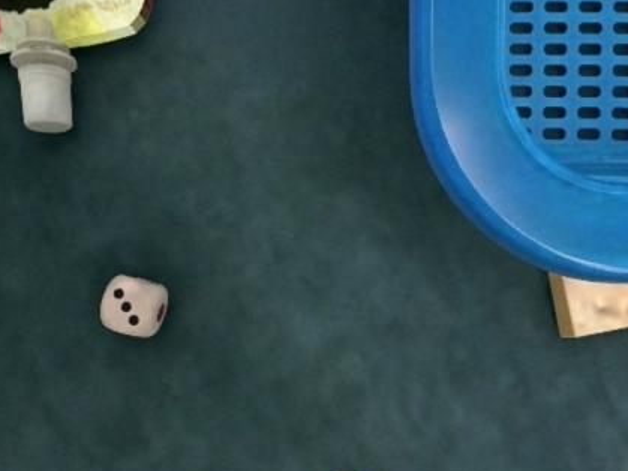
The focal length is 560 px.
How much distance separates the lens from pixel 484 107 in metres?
0.096

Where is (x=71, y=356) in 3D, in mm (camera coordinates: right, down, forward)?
(-87, 43, 194)

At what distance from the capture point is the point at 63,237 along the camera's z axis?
7.78 inches

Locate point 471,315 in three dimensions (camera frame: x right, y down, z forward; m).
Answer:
(0.056, 0.029, 0.196)

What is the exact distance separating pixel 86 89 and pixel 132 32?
2.7 centimetres

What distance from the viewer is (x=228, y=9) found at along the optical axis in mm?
205

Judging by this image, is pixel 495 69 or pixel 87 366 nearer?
pixel 495 69

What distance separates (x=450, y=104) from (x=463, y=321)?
0.382 feet

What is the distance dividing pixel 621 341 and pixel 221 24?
0.181 meters

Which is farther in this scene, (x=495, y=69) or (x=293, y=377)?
(x=293, y=377)

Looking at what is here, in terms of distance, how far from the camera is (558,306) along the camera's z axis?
19.3 centimetres

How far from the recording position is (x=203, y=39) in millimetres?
204

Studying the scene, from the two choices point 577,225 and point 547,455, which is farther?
point 547,455

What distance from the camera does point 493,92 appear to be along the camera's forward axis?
0.316ft

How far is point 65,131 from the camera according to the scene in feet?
0.646

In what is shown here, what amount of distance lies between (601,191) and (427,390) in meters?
0.117

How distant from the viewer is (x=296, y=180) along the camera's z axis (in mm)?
200

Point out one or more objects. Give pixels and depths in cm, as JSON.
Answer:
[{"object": "white die", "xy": [126, 315], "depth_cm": 17.7}, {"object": "blue basket", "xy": [511, 194], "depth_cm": 9.5}]
